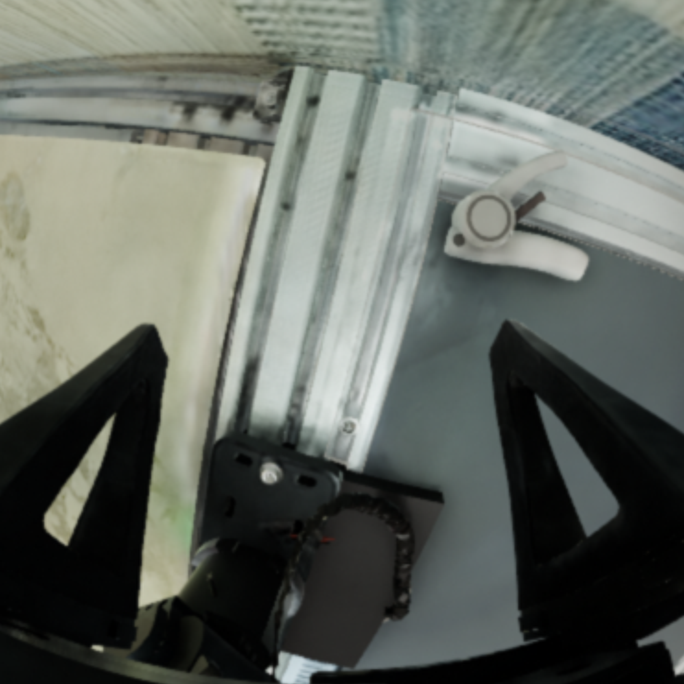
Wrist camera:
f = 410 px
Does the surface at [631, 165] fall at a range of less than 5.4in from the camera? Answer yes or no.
no
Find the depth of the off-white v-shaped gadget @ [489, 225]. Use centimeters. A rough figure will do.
17cm
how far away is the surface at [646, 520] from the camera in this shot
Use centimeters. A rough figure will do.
5cm
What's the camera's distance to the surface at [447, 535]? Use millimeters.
232mm
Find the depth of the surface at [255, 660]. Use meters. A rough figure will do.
0.17m
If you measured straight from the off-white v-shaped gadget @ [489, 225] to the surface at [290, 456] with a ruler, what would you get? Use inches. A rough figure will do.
6in
